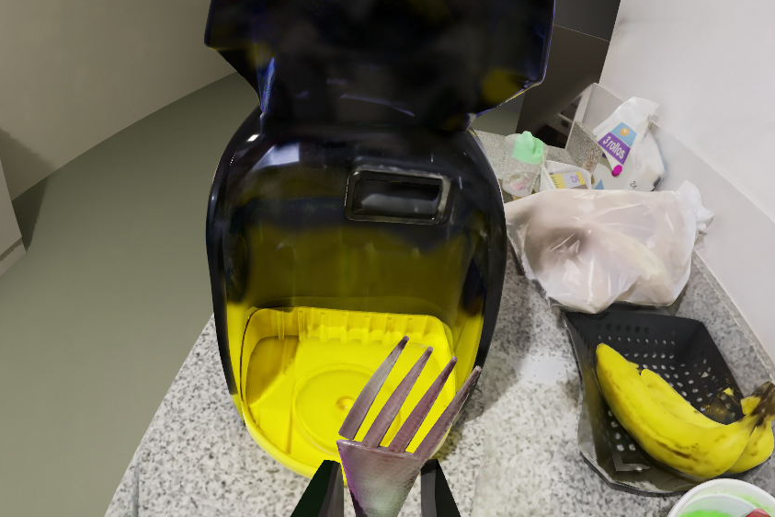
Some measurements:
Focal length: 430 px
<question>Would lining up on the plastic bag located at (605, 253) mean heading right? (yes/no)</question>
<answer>Yes</answer>
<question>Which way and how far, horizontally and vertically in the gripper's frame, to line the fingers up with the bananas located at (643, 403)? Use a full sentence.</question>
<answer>To line the gripper up with the bananas located at (643, 403) in its own frame, it should move 22 cm to the right and 12 cm down.</answer>
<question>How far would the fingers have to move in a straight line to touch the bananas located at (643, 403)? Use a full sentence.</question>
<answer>The gap between the jaw tips and the bananas is about 33 cm.</answer>
